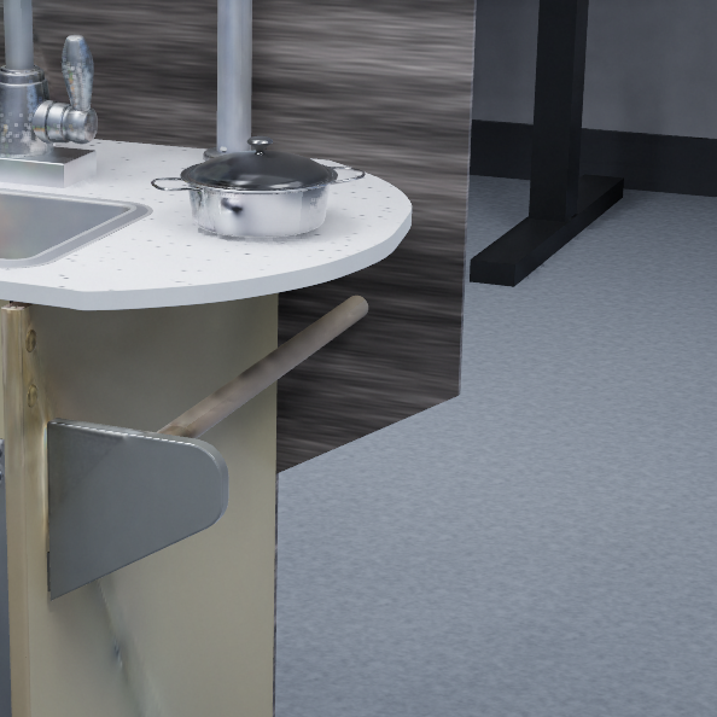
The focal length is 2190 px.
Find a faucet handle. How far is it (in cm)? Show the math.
Location: (79, 128)
Endpoints: (72, 35), (72, 142)
Apparent size = 142 − 35 = 107 px
True size ≈ 7.4 cm
Depth = focal length × true size ÷ apparent size = 2190 × 7.4 ÷ 107 = 151.5 cm
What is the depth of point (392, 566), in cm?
225.9
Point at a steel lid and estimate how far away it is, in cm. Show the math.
Location: (267, 178)
Endpoints: (201, 163), (319, 163)
Apparent size = 319 − 201 = 118 px
True size ≈ 7.4 cm
Depth = focal length × true size ÷ apparent size = 2190 × 7.4 ÷ 118 = 137.3 cm
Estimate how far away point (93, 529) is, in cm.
131.2
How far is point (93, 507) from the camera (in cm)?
130.8
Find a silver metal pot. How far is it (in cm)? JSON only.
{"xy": [310, 211], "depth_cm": 135.7}
